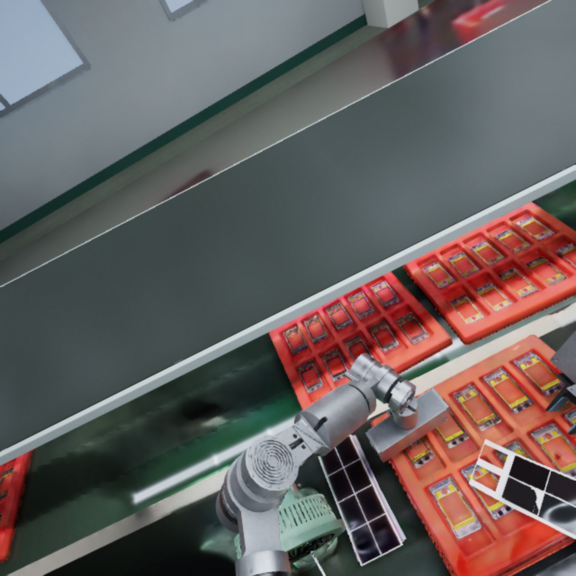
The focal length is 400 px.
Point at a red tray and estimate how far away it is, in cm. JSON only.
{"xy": [502, 556], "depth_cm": 67.8}
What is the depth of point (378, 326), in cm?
113.4
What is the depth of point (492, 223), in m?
1.211
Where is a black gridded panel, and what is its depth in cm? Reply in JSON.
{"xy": [360, 496], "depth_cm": 85.5}
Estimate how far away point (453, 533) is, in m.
0.735
